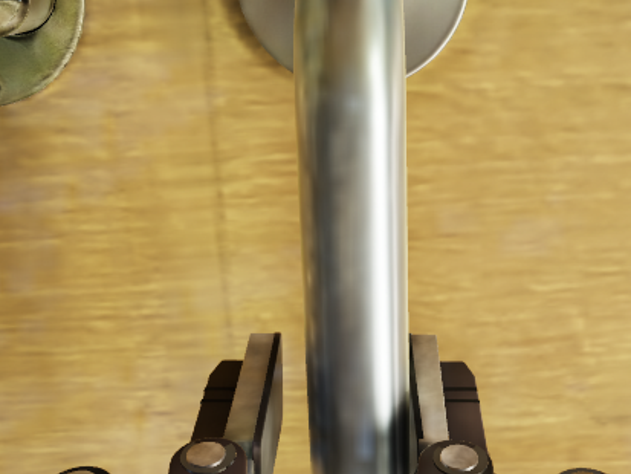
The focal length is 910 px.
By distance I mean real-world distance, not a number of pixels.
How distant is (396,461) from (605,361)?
0.08 m

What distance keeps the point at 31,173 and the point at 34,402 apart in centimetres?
5.8

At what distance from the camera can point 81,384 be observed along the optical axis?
22.6 centimetres

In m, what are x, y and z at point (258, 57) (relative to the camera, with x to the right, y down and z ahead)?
(-0.012, -0.039, 0.200)

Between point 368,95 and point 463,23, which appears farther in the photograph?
point 463,23

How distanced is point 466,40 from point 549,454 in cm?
10.4

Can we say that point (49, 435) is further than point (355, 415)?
Yes

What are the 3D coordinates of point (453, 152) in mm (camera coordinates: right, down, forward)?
(31, -19, 204)

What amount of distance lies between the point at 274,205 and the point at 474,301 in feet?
0.17

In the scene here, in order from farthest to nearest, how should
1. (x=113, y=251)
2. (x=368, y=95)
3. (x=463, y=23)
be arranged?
(x=113, y=251) → (x=463, y=23) → (x=368, y=95)

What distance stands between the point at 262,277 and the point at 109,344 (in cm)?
4.1

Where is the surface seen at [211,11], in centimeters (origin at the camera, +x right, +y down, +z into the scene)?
(-2.2, -4.9, 19.8)

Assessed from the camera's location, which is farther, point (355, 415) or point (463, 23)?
point (463, 23)

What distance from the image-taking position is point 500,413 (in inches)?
8.78

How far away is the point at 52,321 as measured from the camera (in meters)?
0.22

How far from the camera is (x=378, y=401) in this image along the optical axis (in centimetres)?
15.9

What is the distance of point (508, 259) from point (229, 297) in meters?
0.07

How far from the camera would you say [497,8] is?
194 mm

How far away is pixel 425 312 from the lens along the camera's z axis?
0.709 ft

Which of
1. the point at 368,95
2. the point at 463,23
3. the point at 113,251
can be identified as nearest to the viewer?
the point at 368,95

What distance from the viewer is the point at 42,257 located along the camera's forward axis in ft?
0.71

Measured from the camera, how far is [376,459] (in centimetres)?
16.2

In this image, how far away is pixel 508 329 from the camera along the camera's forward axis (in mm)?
216
